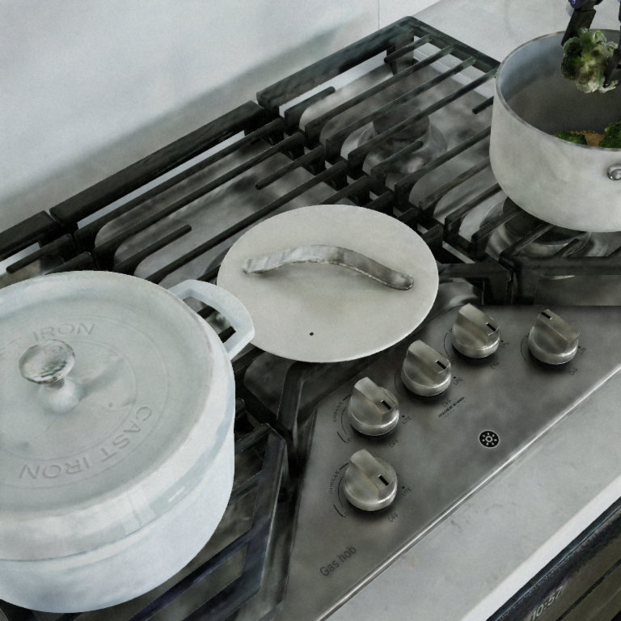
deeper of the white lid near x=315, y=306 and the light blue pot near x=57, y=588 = the white lid
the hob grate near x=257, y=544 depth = 74.8 cm
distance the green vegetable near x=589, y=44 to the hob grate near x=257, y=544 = 50.8 cm
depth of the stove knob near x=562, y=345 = 87.3 cm
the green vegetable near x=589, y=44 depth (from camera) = 87.6 cm
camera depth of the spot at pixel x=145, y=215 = 109.8 cm
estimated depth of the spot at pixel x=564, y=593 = 93.8 cm
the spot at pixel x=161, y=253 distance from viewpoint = 106.4 cm
